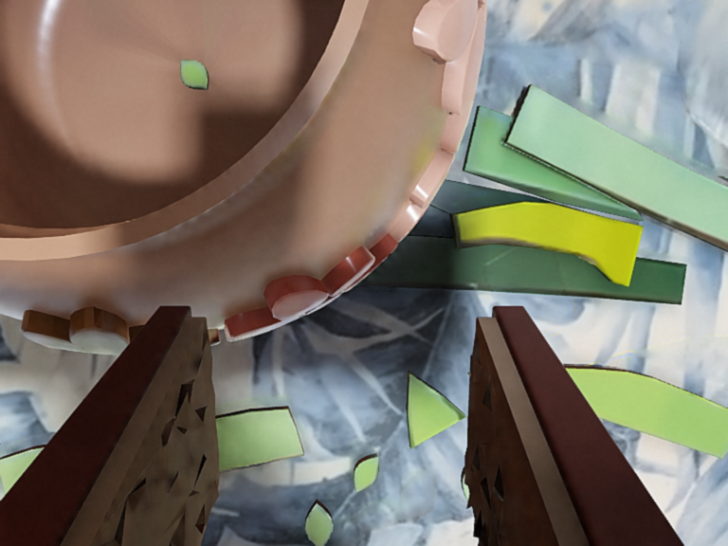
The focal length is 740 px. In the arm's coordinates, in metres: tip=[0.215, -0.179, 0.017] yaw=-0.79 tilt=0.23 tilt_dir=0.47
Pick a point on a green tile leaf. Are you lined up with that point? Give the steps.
Green tile leaf: pixel (190, 72)
Going straight down, the gripper lands at: (327, 294)
Gap right in the picture: about -0.046 m
Gap up in the picture: about 0.063 m
Picture right, in the arm's axes = (cos(yaw), sin(yaw)) = (cos(-0.79), sin(-0.79)) = (0.704, -0.710)
Picture up, in the arm's axes = (-sin(yaw), cos(yaw)) = (0.710, 0.704)
Move = gap right * picture right + gap up * picture up = -0.046 * (0.704, -0.710) + 0.063 * (0.710, 0.704) = (0.012, 0.077) m
Goal = tip + move = (0.215, -0.179) + (0.012, 0.077) = (0.227, -0.102) m
Length of the move = sqrt(0.012^2 + 0.077^2) = 0.078 m
Lined up (within 0.02 m)? 0.078 >= 0.02, so no
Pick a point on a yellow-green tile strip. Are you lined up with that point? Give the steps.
Yellow-green tile strip: pixel (581, 229)
Going straight down, the gripper lands at: (327, 294)
Gap right in the picture: about 0.101 m
Gap up in the picture: about 0.004 m
Picture right, in the arm's axes = (cos(yaw), sin(yaw)) = (cos(-0.79), sin(-0.79)) = (0.704, -0.710)
Picture up, in the arm's axes = (-sin(yaw), cos(yaw)) = (0.710, 0.704)
Move = gap right * picture right + gap up * picture up = 0.101 * (0.704, -0.710) + 0.004 * (0.710, 0.704) = (0.074, -0.069) m
Goal = tip + move = (0.215, -0.179) + (0.074, -0.069) = (0.289, -0.248) m
Length of the move = sqrt(0.074^2 + (-0.069)^2) = 0.101 m
Lined up (within 0.02 m)? 0.101 >= 0.02, so no
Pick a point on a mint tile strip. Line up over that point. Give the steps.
Mint tile strip: pixel (651, 173)
Going straight down, the gripper lands at: (327, 294)
Gap right in the picture: about 0.128 m
Gap up in the picture: about 0.025 m
Picture right, in the arm's axes = (cos(yaw), sin(yaw)) = (cos(-0.79), sin(-0.79)) = (0.704, -0.710)
Picture up, in the arm's axes = (-sin(yaw), cos(yaw)) = (0.710, 0.704)
Move = gap right * picture right + gap up * picture up = 0.128 * (0.704, -0.710) + 0.025 * (0.710, 0.704) = (0.108, -0.073) m
Goal = tip + move = (0.215, -0.179) + (0.108, -0.073) = (0.323, -0.252) m
Length of the move = sqrt(0.108^2 + (-0.073)^2) = 0.130 m
Lined up to begin with (within 0.02 m)? 0.130 >= 0.02, so no
